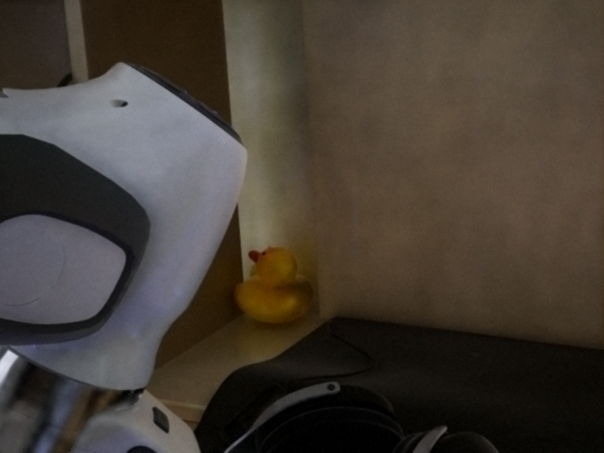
Query: Looking at this photo, what's the depth of the yellow rubber duck at [284, 299] in inches?
Result: roughly 45.1 inches
Query: Looking at this photo, what's the depth of the surface at [194, 333] in inches?
Result: roughly 44.1 inches
Query: Looking at this photo, what's the depth of the surface at [517, 357] in inches?
Result: roughly 40.3 inches
Query: Looking at this photo, what's the depth of the surface at [259, 343] in inches?
Result: roughly 44.0 inches
